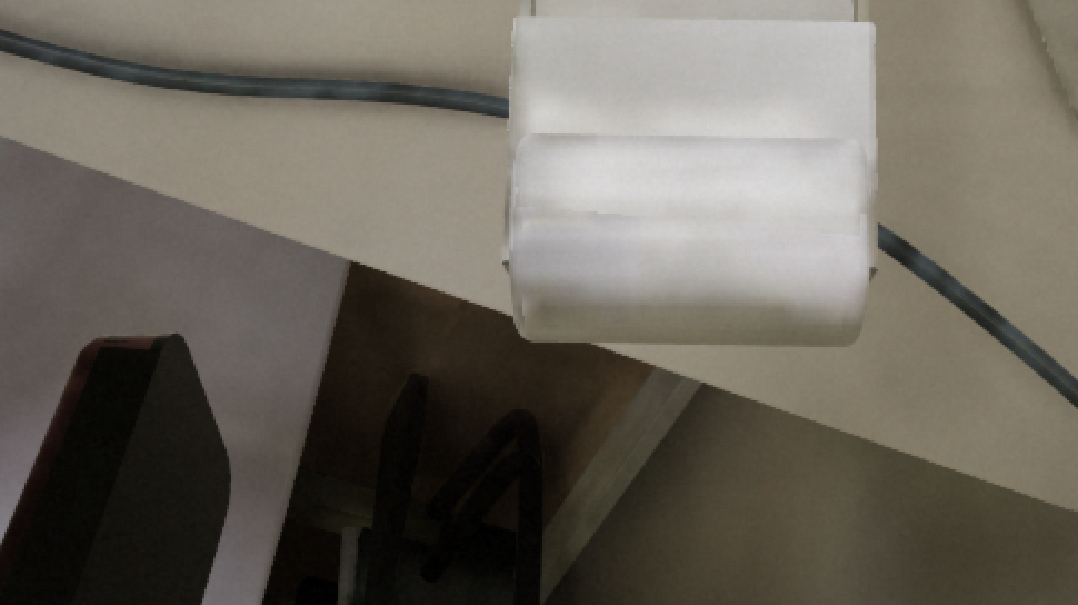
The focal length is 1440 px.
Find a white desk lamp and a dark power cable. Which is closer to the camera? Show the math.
White desk lamp: pixel (750, 65), depth: about 13.7 cm
Dark power cable: pixel (250, 90), depth: about 59.5 cm
Comparison: 13.7 < 59.5
Closer to the camera: white desk lamp
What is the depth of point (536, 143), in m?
0.134
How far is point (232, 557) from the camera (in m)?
1.195
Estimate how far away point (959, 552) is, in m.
1.066
